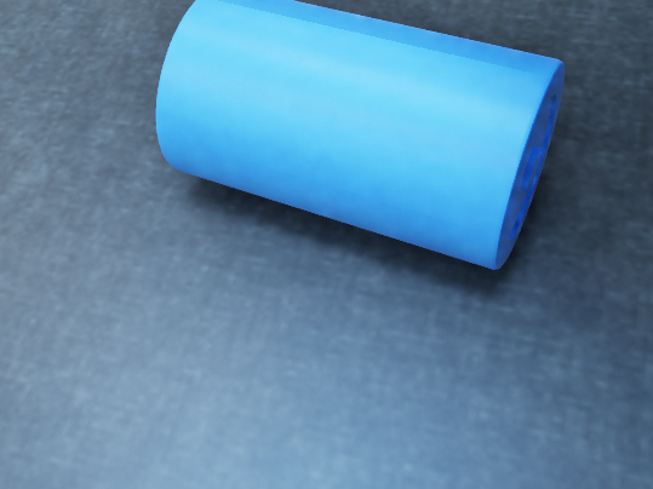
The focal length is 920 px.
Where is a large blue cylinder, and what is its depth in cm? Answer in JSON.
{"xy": [337, 111], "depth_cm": 13.6}
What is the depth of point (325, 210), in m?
0.146
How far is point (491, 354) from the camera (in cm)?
14.3
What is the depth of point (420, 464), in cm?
13.4
